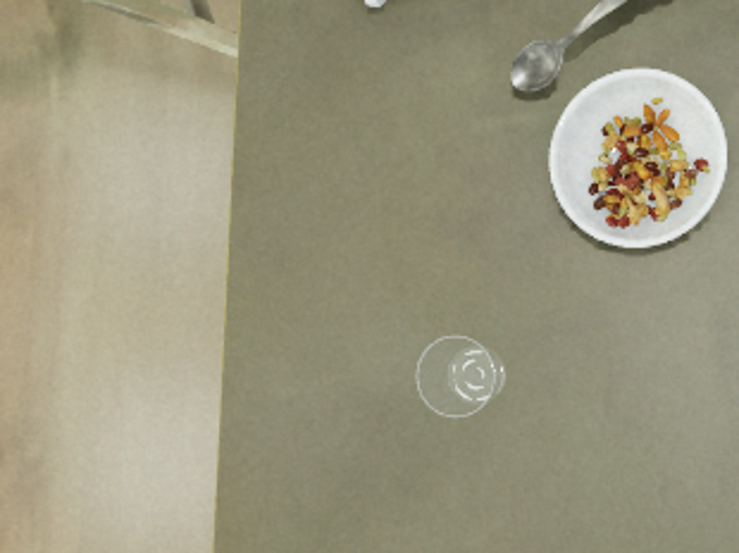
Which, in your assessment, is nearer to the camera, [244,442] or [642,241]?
[642,241]

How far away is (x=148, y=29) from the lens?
254.6cm

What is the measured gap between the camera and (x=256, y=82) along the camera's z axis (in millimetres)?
1466

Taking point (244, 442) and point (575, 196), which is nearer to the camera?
point (575, 196)

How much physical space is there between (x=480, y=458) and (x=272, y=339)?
9.92 inches

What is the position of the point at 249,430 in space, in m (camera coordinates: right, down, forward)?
(-0.124, 0.160, 1.448)

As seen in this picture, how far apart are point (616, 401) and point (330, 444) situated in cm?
29.9

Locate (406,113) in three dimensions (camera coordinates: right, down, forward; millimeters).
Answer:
(38, -165, 1410)

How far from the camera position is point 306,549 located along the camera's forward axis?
1421mm

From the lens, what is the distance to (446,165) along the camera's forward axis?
1393 mm

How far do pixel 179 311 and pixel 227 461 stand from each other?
106.6cm

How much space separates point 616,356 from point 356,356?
0.27 m

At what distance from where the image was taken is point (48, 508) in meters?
2.56

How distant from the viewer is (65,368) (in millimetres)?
2565

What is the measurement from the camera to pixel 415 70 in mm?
1409

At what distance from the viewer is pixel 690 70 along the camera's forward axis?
4.323 feet
